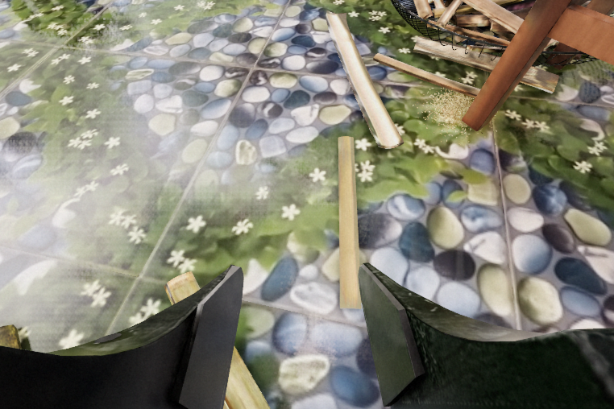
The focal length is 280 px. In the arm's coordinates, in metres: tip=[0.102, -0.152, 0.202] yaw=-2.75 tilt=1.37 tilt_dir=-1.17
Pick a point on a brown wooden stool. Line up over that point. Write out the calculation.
Brown wooden stool: pixel (562, 18)
Going straight down, the gripper lands at: (310, 321)
Gap right in the picture ≈ 0.262 m
Gap up in the picture ≈ 0.249 m
Picture right, in the arm's axes = (cos(yaw), sin(yaw)) = (cos(-2.75), sin(-2.75)) = (-0.924, -0.382)
Picture up, in the arm's axes = (-sin(yaw), cos(yaw)) = (0.382, -0.924)
Move = gap right · picture right + gap up · picture up = 0.262 · (-0.924, -0.382) + 0.249 · (0.382, -0.924) = (-0.147, -0.330) m
New position = tip + move = (0.102, -0.152) + (-0.147, -0.330) = (-0.045, -0.482) m
Length of the move = √((-0.147)² + (-0.330)²) = 0.361 m
Lined up to begin with (within 0.02 m)? 0.361 ≥ 0.02, so no
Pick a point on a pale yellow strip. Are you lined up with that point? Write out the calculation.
Pale yellow strip: pixel (347, 179)
Going straight down, the gripper lands at: (310, 321)
Gap right in the picture ≈ 0.055 m
Gap up in the picture ≈ 0.174 m
Picture right, in the arm's axes = (cos(yaw), sin(yaw)) = (cos(-2.75), sin(-2.75)) = (-0.924, -0.382)
Picture up, in the arm's axes = (-sin(yaw), cos(yaw)) = (0.382, -0.924)
Move = gap right · picture right + gap up · picture up = 0.055 · (-0.924, -0.382) + 0.174 · (0.382, -0.924) = (0.016, -0.182) m
New position = tip + move = (0.102, -0.152) + (0.016, -0.182) = (0.118, -0.334) m
Length of the move = √(0.016² + (-0.182)²) = 0.183 m
Lined up (within 0.02 m)? 0.183 ≥ 0.02, so no
